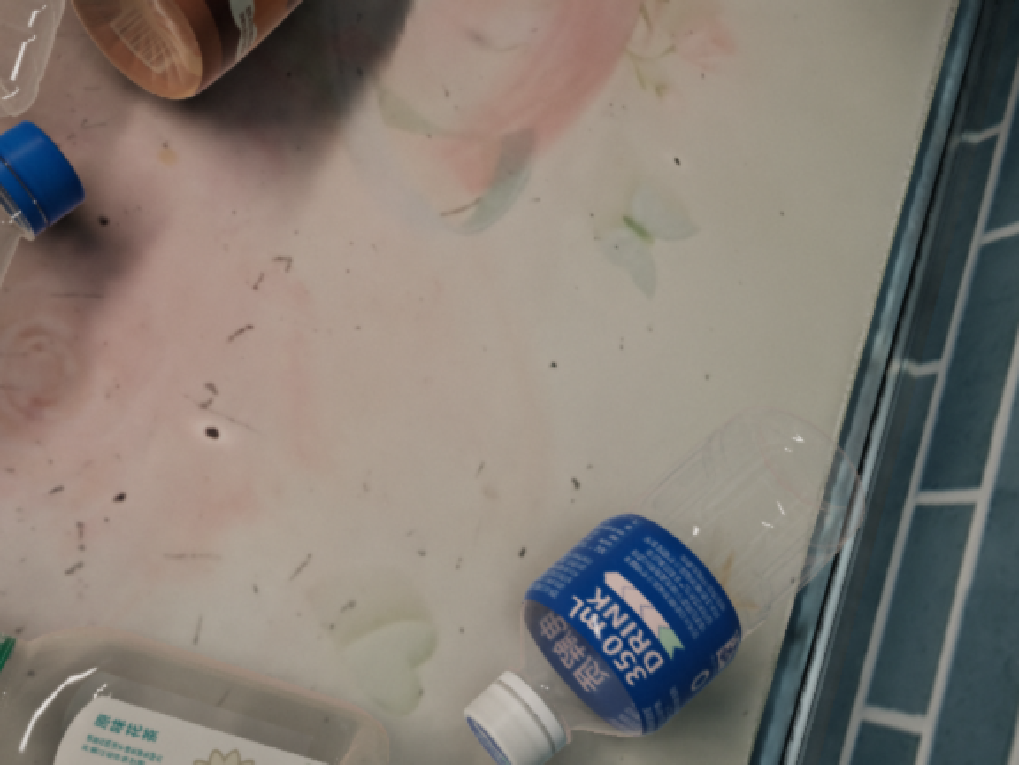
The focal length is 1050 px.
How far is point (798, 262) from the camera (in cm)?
44.9
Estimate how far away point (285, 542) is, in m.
0.365
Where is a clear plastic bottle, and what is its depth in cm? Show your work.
Pixel: (713, 583)
Endpoints: (544, 700), (836, 443)
Size in pixels = √((836 − 544)² + (700 − 443)²) = 389 px
Actual size ≈ 13.5 cm
Depth = focal length × actual size / size in pixels = 1050 × 13.5 / 389 = 36.4 cm
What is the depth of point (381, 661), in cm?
37.0
